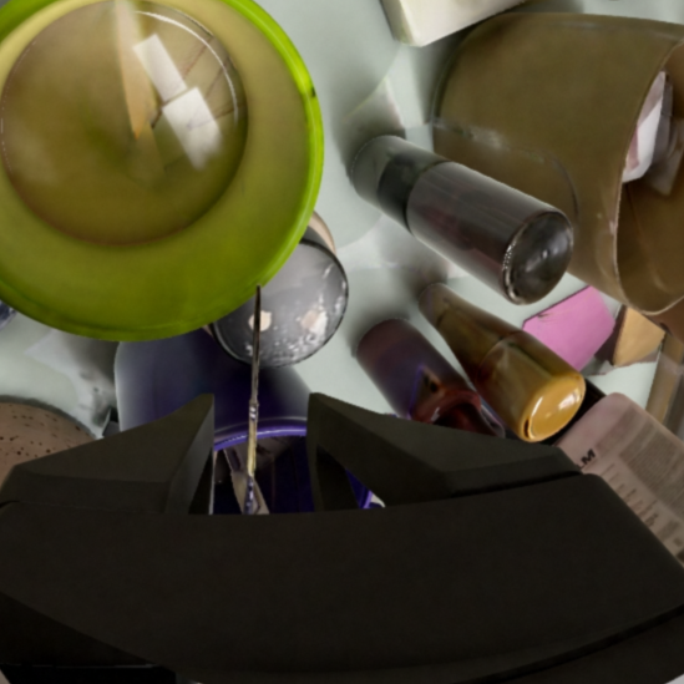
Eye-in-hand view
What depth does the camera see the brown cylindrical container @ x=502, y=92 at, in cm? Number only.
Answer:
18.6
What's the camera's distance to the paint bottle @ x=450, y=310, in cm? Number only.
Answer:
25.5
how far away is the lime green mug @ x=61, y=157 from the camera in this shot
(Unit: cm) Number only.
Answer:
13.5
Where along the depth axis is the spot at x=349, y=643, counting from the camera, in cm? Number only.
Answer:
4.1
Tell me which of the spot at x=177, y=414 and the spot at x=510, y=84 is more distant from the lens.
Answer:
spot at x=510, y=84
